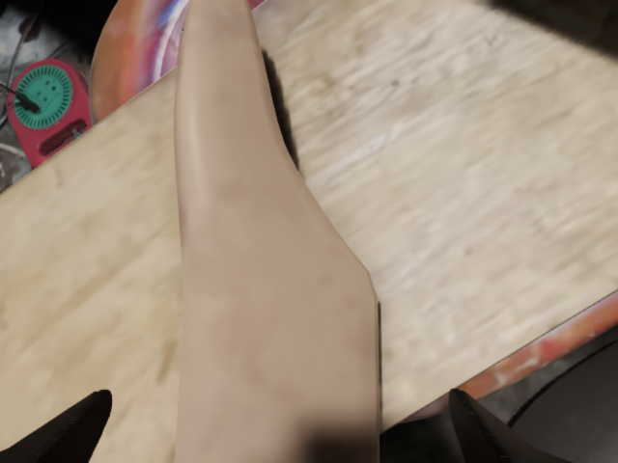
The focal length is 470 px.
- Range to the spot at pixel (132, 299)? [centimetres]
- 19.5 centimetres
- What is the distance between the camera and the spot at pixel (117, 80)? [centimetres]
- 22.8 centimetres
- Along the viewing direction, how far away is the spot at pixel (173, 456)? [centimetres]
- 18.3 centimetres
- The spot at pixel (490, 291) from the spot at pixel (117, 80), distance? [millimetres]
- 192 millimetres
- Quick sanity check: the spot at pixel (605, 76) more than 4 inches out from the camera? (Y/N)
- Y
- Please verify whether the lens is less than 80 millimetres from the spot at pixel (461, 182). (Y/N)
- N
